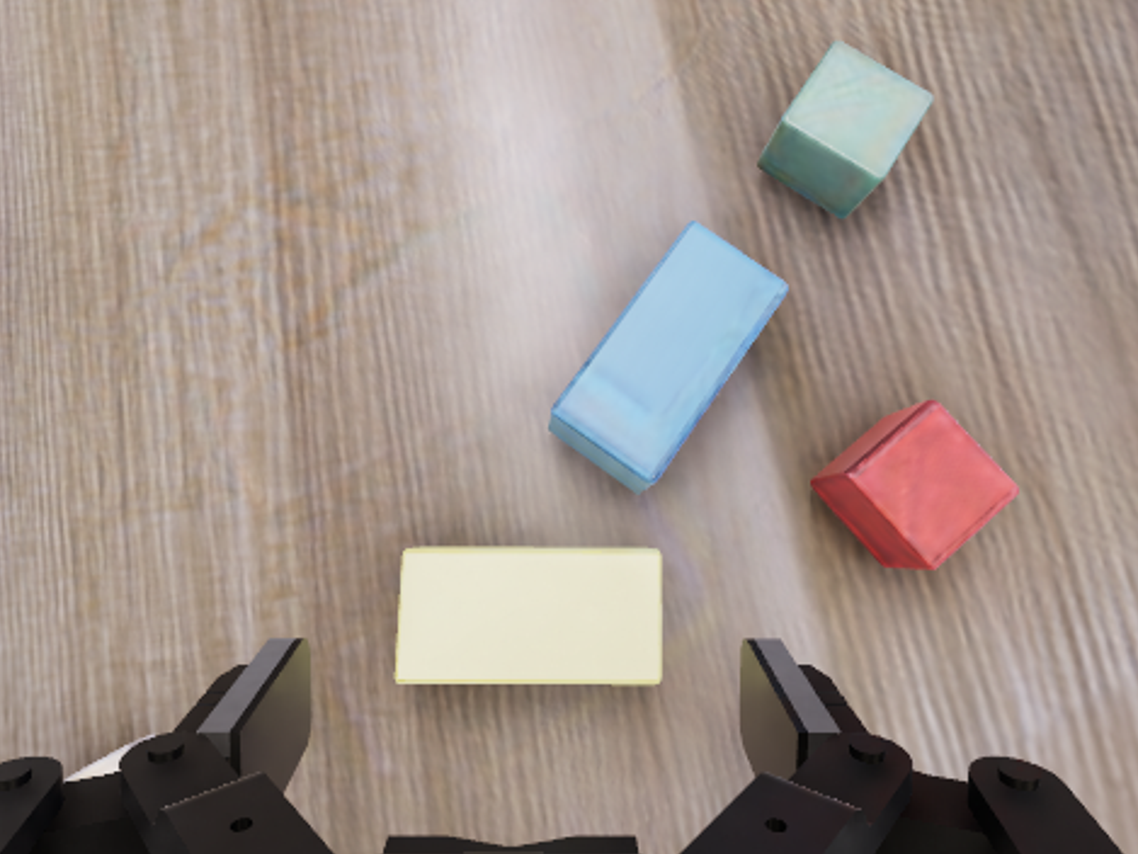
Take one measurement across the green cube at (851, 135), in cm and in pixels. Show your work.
True size ≈ 3.0 cm
Endpoints: (794, 99), (894, 162)
Size in pixels = √((894 - 794)² + (162 - 99)²) = 118 px
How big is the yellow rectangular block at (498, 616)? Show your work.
True size ≈ 6.0 cm
Endpoints: (398, 616), (662, 616)
Size in pixels = 662 - 398 = 264 px
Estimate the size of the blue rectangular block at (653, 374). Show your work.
True size ≈ 6.3 cm
Endpoints: (592, 460), (741, 252)
Size in pixels = √((741 - 592)² + (460 - 252)²) = 256 px
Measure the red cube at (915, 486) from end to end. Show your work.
True size ≈ 3.9 cm
Endpoints: (858, 538), (970, 437)
Size in pixels = √((970 - 858)² + (538 - 437)²) = 151 px
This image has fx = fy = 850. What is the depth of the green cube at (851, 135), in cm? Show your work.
Distance = focal length × true size / size in pixels = 850 × 3.0 / 118 = 21.6 cm
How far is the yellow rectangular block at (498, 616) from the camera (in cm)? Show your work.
Distance = focal length × true size / size in pixels = 850 × 6.0 / 264 = 19.3 cm
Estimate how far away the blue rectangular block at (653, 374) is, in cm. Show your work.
Distance = focal length × true size / size in pixels = 850 × 6.3 / 256 = 20.9 cm
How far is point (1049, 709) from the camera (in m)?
0.215
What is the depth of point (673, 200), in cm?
24.5
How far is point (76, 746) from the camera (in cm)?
21.3
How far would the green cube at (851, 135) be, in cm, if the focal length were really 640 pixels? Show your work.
Distance = focal length × true size / size in pixels = 640 × 3.0 / 118 = 16.3 cm
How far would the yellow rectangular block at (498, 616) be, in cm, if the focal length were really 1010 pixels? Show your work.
Distance = focal length × true size / size in pixels = 1010 × 6.0 / 264 = 23.0 cm
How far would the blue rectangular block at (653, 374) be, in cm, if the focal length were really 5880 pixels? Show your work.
Distance = focal length × true size / size in pixels = 5880 × 6.3 / 256 = 144.7 cm
